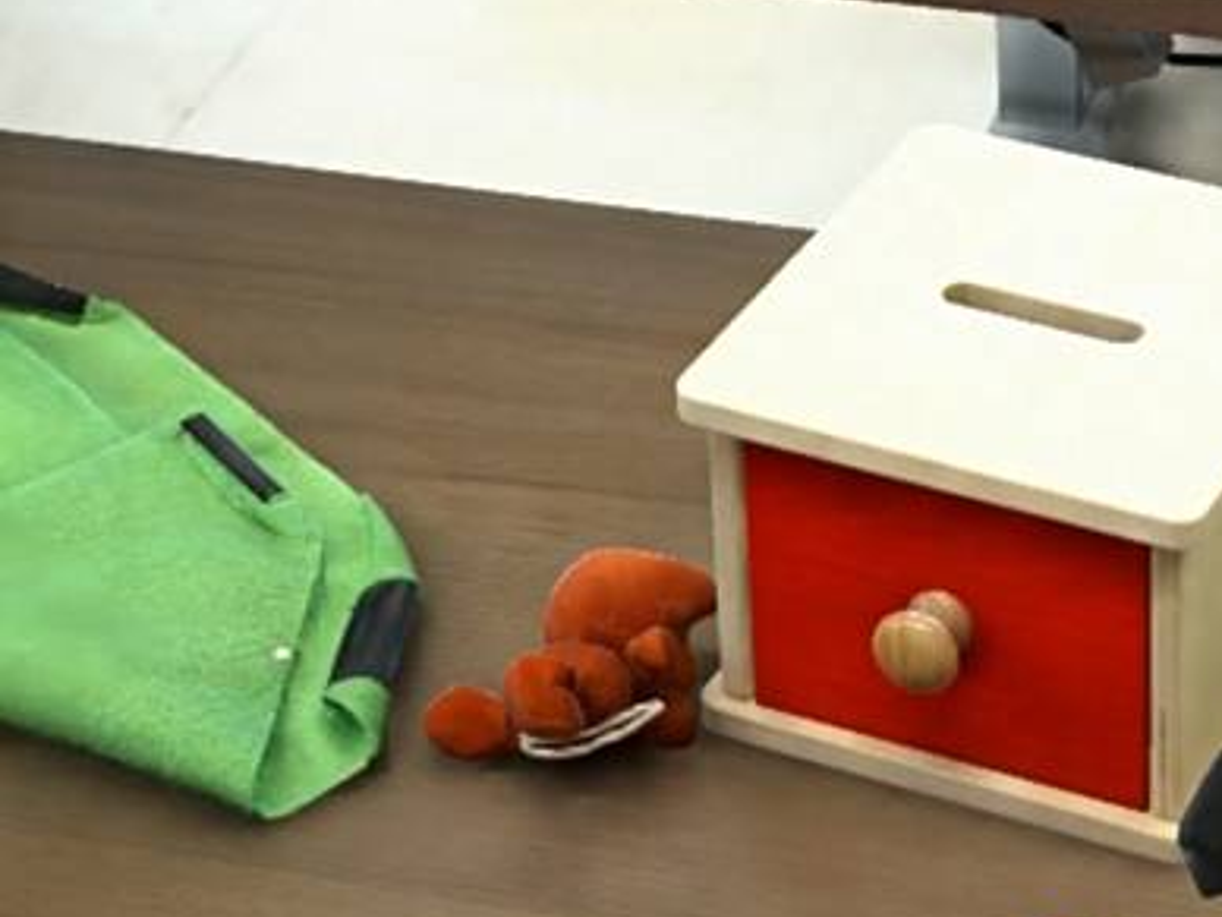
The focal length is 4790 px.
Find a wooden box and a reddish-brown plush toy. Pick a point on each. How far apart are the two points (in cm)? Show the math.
Wooden box: pixel (968, 360), depth: about 124.2 cm
Reddish-brown plush toy: pixel (603, 631), depth: about 127.3 cm
Offset across the image: about 12.2 cm
Depth offset = 127.3 - 124.2 = 3.1 cm
Straight-line distance = sqrt(offset across the image^2 + depth offset^2) = sqrt(12.2^2 + 3.1^2) = 12.6 cm
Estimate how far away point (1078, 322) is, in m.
1.266
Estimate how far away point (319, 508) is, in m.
1.376
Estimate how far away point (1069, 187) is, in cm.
131.7
